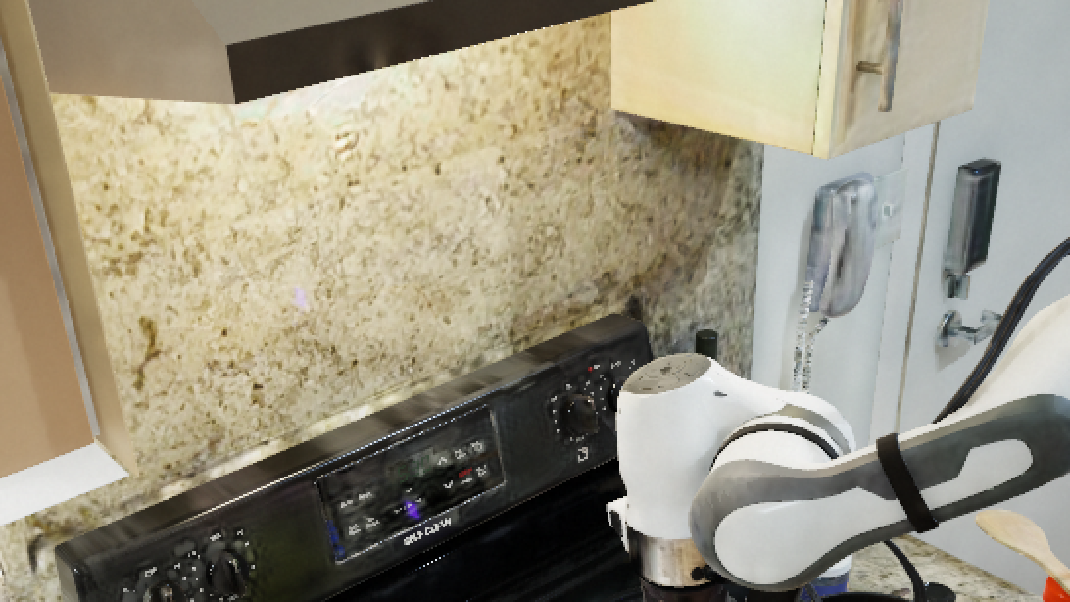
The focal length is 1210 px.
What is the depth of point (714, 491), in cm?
84.8
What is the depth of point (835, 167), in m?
1.708
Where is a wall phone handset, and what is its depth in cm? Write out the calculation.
Location: (841, 226)
Edges: (834, 317), (849, 174)
Size in the image = √((849 − 834)² + (317 − 174)²) = 144 px
True size ≈ 20.0 cm
Distance from the camera = focal length × true size / size in the image = 1210 × 20.0 / 144 = 168.1 cm
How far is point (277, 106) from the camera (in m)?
1.148
